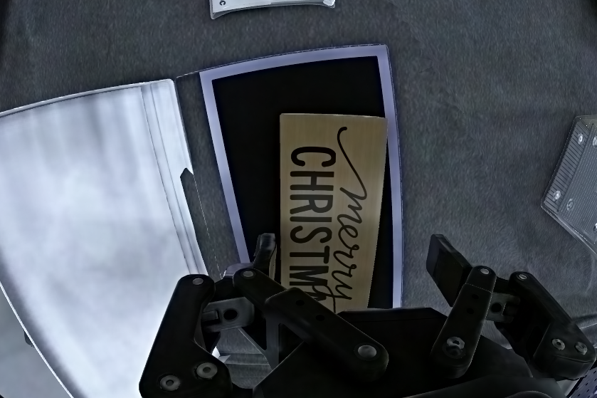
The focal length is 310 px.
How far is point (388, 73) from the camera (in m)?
0.151
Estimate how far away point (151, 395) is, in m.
0.064
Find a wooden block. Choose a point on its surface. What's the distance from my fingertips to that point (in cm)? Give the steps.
Where the fingertips would meet: pixel (352, 240), depth ≈ 17.2 cm
Wooden block: pixel (321, 226), depth ≈ 15.9 cm
Forward = object depth - fingertip depth = 15.9 - 17.2 = -1.3 cm
Right of the fingertips ≈ -1.9 cm
Down from the fingertips ≈ -0.8 cm
Straight-line distance = sqrt(forward^2 + right^2 + down^2) = sqrt((-1.3)^2 + (-1.9)^2 + (-0.8)^2) = 2.4 cm
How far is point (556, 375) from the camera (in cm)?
6.7
